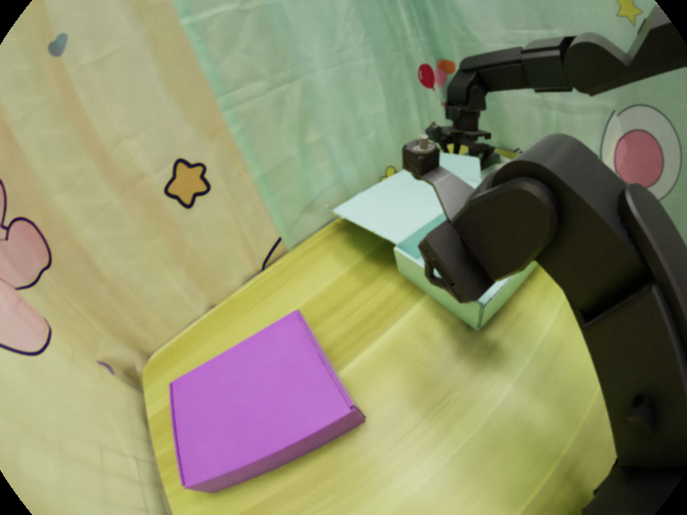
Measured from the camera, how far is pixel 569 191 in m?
0.101

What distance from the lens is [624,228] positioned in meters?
0.086

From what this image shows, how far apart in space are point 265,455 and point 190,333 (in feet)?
1.054

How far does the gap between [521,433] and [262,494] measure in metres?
0.282

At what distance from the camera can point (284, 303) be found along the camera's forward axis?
0.442 m

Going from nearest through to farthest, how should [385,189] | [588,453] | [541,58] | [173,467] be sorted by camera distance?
[588,453]
[173,467]
[541,58]
[385,189]

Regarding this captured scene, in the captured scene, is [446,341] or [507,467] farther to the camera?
[446,341]

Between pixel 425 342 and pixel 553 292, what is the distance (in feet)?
0.625

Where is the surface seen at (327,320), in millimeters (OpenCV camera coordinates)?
(-22, 90, 390)

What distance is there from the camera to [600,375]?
0.334ft

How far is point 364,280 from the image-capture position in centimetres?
42.7

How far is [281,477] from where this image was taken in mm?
234

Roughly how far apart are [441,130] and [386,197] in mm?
177

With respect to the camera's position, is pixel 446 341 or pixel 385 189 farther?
pixel 385 189

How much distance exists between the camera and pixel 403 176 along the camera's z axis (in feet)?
1.872

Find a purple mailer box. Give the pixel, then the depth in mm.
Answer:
(281, 397), 263 mm

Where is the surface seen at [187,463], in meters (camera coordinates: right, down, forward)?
(-0.175, 0.231, 0.217)

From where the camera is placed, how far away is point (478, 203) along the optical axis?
0.153 meters
